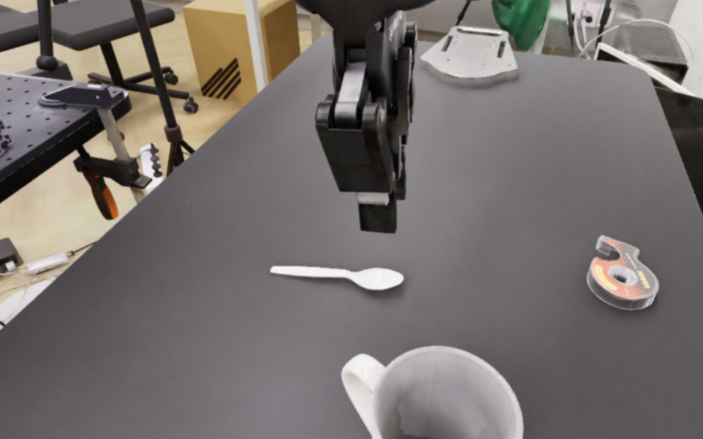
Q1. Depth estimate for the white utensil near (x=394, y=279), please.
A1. 506 mm

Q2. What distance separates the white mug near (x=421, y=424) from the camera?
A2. 348 mm

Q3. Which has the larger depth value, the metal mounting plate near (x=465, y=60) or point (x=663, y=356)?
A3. the metal mounting plate near (x=465, y=60)

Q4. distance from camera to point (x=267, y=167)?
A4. 688 mm

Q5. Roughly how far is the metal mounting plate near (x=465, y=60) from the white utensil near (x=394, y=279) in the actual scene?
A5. 594 mm

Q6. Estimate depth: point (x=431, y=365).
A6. 308 mm

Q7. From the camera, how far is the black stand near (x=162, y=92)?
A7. 1186 mm

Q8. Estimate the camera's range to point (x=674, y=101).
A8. 1157 mm

